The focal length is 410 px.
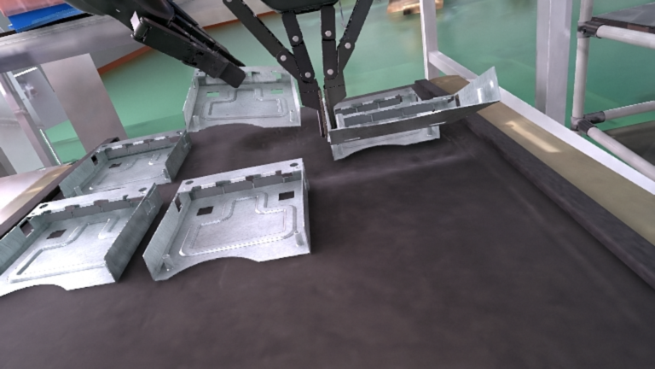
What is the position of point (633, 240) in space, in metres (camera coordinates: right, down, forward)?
(0.175, 0.032, 0.236)

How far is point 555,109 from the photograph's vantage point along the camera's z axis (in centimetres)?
64.3

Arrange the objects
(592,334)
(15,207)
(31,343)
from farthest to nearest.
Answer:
(15,207), (31,343), (592,334)

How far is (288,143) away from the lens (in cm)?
50.7

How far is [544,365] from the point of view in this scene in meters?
0.186

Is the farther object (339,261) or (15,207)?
(15,207)

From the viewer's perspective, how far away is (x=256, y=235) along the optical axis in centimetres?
31.9

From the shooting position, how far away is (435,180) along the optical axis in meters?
0.348

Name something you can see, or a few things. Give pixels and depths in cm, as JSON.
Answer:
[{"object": "silver metal accessory", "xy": [244, 100], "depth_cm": 46.7}]

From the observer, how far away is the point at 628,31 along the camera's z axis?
91.7cm

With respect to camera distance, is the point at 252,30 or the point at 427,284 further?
the point at 252,30

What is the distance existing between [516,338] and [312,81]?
217mm

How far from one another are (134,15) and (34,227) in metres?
0.219

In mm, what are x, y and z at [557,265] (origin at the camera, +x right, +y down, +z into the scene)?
(133, 47, 239)

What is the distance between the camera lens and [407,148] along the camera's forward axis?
17.31 inches

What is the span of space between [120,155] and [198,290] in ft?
1.112

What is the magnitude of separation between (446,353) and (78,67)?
5.136 feet

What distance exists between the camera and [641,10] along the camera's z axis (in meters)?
0.995
